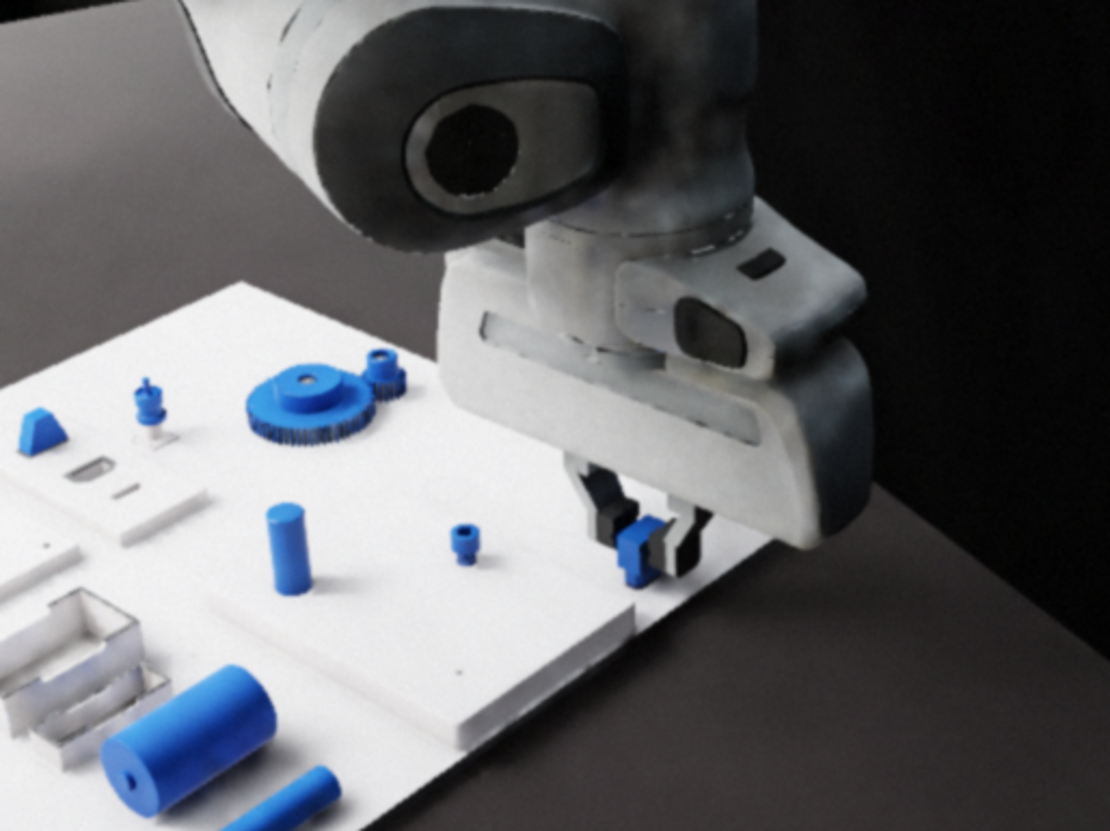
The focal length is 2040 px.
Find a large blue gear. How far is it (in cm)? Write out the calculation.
Location: (337, 400)
Endpoints: (246, 404), (375, 404)
Size in pixels = 375 − 246 = 129 px
Physical size ≈ 6.3 cm
Distance from the camera = focal length × physical size / size in pixels = 2040 × 6.3 / 129 = 99.6 cm
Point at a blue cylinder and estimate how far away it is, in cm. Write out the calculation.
Location: (279, 514)
Endpoints: (283, 503), (295, 595)
Size in pixels = √((295 − 283)² + (595 − 503)²) = 93 px
Physical size ≈ 3.9 cm
Distance from the camera = focal length × physical size / size in pixels = 2040 × 3.9 / 93 = 85.5 cm
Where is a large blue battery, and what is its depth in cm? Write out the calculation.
Location: (176, 730)
Endpoints: (113, 789), (264, 688)
Size in pixels = √((264 − 113)² + (789 − 688)²) = 182 px
Physical size ≈ 6.6 cm
Distance from the camera = focal length × physical size / size in pixels = 2040 × 6.6 / 182 = 74.0 cm
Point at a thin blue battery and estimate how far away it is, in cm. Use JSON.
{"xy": [322, 782], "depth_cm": 74.4}
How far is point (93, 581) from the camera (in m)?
0.881
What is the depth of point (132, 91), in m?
1.402
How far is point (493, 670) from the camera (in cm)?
79.8
